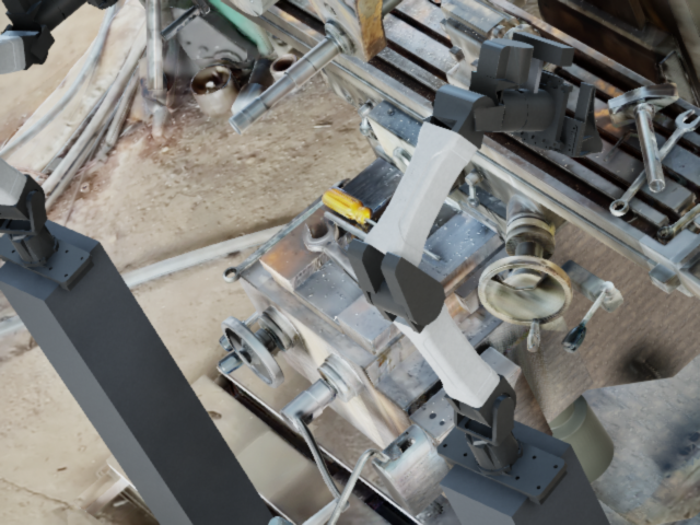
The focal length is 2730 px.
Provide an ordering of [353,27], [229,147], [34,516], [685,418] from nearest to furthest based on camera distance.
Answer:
[353,27], [685,418], [34,516], [229,147]

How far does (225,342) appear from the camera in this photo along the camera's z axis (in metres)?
4.76

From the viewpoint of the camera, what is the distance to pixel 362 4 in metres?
4.07

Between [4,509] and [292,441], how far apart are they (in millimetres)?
636

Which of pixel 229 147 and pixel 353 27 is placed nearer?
pixel 353 27

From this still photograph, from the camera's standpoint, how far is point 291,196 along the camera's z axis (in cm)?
594.3

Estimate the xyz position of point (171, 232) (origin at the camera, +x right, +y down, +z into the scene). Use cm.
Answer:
(-39.4, -6.6, 601.3)

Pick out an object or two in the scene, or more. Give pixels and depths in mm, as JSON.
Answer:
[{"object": "grey wrench", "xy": [683, 129], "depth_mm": 4035}, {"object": "steel arbor", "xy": [242, 118], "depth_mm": 4145}, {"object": "steel hammer", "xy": [645, 104], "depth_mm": 4064}, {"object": "large open-end spanner", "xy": [337, 251], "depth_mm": 4433}, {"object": "yellow screwdriver", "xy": [337, 200], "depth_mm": 4502}]

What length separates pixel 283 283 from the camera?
4.49 metres

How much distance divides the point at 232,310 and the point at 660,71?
5.210 ft

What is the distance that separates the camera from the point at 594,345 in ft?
15.10

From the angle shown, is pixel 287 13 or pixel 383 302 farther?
pixel 287 13

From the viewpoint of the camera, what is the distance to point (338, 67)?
4.52 m

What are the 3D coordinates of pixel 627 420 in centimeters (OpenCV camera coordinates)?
(50.3, 28.7, 495.3)

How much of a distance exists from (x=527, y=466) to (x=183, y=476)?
1.15m

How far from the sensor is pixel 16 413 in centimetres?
577.9

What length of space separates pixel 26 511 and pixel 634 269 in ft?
5.18

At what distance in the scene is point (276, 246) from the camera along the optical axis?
14.835 feet
